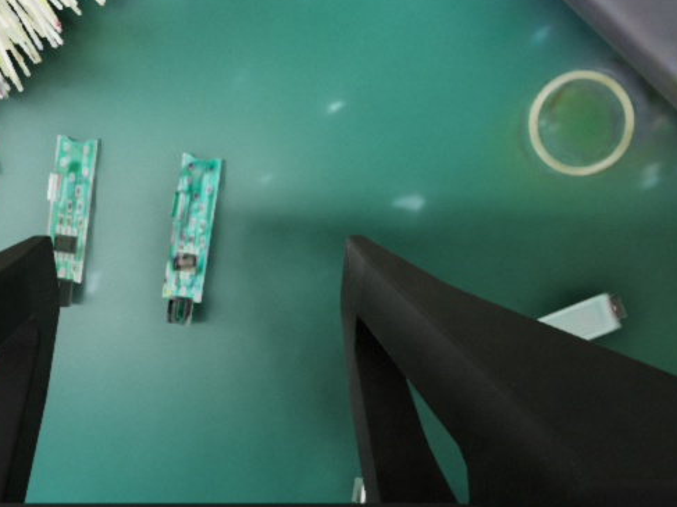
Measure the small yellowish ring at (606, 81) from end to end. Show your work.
Actual span ≈ 2.2 cm
Opposite edges: (543, 160), (619, 84)
Span in the image = √((619 − 543)² + (160 − 84)²) = 107 px
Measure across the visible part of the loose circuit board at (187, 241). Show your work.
Actual span ≈ 3.5 cm
Opposite edges: (176, 323), (200, 160)
Span in the image = √((200 − 176)² + (323 − 160)²) = 165 px
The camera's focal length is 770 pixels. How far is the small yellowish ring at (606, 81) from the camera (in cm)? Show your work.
Distance = focal length × actual span ÷ span in the image = 770 × 2.2 ÷ 107 = 15.8 cm
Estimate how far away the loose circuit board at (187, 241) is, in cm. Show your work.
Distance = focal length × actual span ÷ span in the image = 770 × 3.5 ÷ 165 = 16.3 cm
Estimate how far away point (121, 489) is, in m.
0.17
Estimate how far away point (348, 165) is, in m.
0.17
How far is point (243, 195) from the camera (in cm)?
16.7
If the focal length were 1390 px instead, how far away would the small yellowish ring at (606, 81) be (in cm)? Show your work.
Distance = focal length × actual span ÷ span in the image = 1390 × 2.2 ÷ 107 = 28.6 cm
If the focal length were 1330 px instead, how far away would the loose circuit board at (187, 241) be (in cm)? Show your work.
Distance = focal length × actual span ÷ span in the image = 1330 × 3.5 ÷ 165 = 28.2 cm
